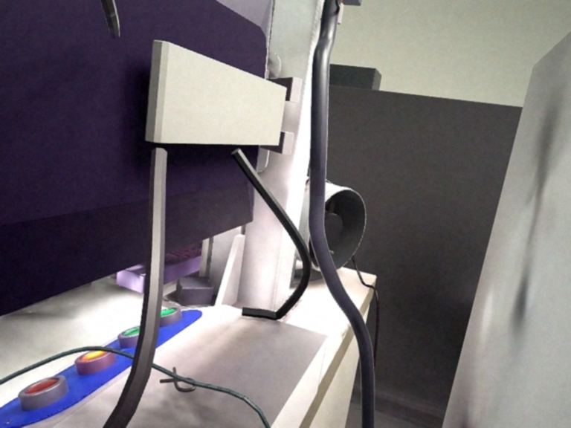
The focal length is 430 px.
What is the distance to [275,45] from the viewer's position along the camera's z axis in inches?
21.60

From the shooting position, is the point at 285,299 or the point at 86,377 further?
the point at 285,299

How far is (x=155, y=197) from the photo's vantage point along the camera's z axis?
0.23 metres

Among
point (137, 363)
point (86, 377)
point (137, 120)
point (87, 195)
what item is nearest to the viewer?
point (137, 363)

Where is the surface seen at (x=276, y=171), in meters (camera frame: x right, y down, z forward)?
(-0.011, -0.057, 0.572)

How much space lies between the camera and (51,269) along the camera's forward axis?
10.07 inches

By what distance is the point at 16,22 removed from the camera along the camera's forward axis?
0.643 feet

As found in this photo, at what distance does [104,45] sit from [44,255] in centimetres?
12.4

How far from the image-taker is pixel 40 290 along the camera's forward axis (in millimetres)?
258

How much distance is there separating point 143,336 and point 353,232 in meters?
0.63

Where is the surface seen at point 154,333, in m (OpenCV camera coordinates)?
(-0.061, 0.055, 0.200)

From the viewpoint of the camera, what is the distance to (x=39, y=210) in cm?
22.3

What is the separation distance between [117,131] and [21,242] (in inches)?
3.35

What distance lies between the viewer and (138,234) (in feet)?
1.05

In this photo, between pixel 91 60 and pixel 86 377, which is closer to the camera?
pixel 91 60

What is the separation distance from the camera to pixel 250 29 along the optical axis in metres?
0.40
